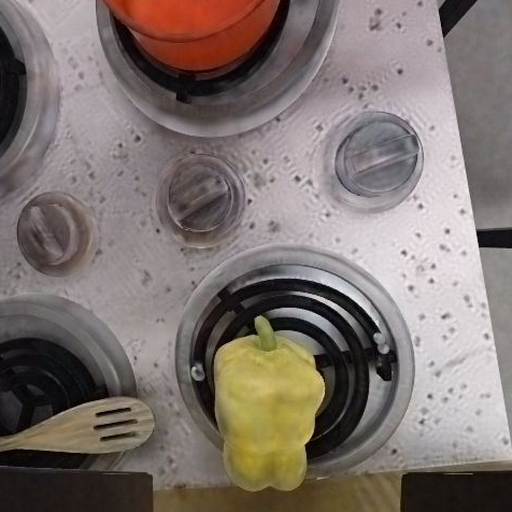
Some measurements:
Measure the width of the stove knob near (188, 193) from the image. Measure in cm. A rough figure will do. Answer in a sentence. The true width of the stove knob near (188, 193) is 4 cm.
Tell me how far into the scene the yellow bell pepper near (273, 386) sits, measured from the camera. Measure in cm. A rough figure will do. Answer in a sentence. Seen from the camera, the yellow bell pepper near (273, 386) lies at a depth of 10 cm.
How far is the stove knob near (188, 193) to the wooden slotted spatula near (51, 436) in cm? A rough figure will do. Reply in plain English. Straight-line distance, the stove knob near (188, 193) to the wooden slotted spatula near (51, 436): 16 cm.
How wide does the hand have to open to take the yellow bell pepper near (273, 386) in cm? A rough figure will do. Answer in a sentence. The yellow bell pepper near (273, 386) has a width of 4 cm.
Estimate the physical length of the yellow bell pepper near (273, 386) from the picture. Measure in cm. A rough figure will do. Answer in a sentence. Measured end to end, the yellow bell pepper near (273, 386) is approximately 7 cm.
